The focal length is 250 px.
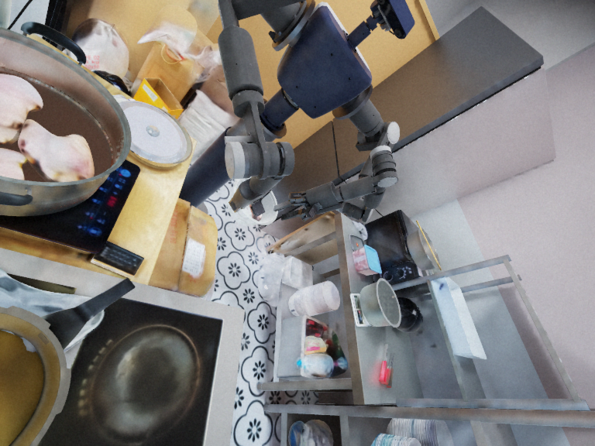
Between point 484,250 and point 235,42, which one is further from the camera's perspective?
point 484,250

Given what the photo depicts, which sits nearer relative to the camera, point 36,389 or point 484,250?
point 36,389

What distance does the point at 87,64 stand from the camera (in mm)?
1496

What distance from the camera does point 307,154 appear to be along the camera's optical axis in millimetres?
2033

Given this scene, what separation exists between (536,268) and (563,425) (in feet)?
2.822

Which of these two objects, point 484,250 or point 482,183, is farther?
point 482,183

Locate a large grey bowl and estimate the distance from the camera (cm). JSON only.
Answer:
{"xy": [386, 312], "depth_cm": 137.1}

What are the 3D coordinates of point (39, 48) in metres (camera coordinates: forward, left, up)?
(0.498, 0.507, 0.343)

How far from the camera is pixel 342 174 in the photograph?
163.3 centimetres

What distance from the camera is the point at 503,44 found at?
121.9 centimetres

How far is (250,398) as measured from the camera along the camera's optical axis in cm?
153.1

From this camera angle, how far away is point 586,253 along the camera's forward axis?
127.3cm

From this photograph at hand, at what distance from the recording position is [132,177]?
2.312 ft

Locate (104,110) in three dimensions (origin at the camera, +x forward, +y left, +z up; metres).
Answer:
(0.585, 0.445, 0.259)

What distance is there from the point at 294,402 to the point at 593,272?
183.7 centimetres

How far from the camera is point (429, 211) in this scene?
1940 millimetres

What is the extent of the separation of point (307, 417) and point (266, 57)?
2271 millimetres

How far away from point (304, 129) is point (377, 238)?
1080 mm
